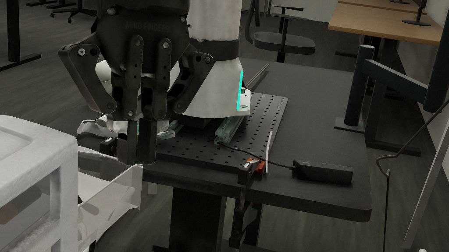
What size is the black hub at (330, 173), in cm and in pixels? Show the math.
Real size ≈ 9.3 cm
Opposite edges: (295, 169), (351, 176)
Size in the image = √((351 − 295)² + (176 − 169)²) = 56 px
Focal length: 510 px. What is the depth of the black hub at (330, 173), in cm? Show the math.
Depth = focal length × real size ÷ size in the image = 510 × 9.3 ÷ 56 = 84.7 cm
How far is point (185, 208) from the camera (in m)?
0.91
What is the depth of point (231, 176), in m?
0.83
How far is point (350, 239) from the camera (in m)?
2.18
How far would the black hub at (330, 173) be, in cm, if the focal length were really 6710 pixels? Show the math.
Depth = focal length × real size ÷ size in the image = 6710 × 9.3 ÷ 56 = 1114.3 cm
